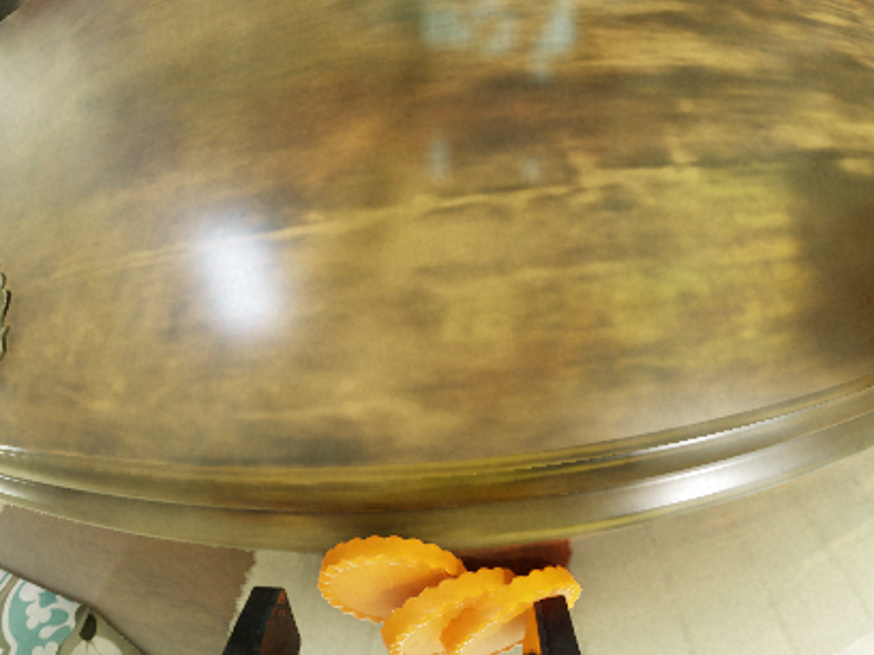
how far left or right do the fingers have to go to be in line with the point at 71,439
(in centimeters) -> 8.7 centimeters left or so.
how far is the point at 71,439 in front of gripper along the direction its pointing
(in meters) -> About 0.012 meters, forward only.
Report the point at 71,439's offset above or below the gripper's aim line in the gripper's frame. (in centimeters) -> It's 3.0 centimeters up.
